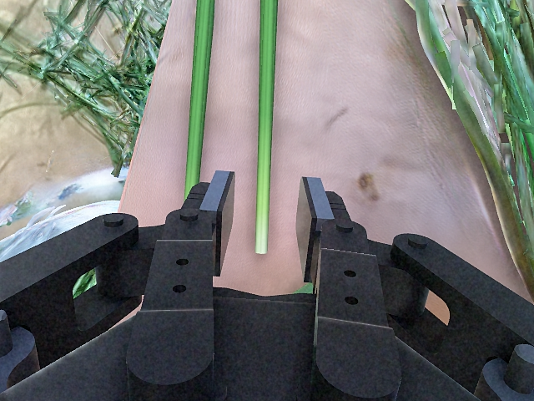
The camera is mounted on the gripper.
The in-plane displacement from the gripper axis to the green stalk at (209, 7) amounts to 30 mm to the left and 66 mm up.
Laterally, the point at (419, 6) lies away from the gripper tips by 73 mm to the right.
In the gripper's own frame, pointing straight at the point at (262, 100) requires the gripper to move up.
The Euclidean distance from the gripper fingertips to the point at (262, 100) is 84 mm.
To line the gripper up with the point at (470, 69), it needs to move 99 mm to the right.
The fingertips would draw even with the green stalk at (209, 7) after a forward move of 95 mm.
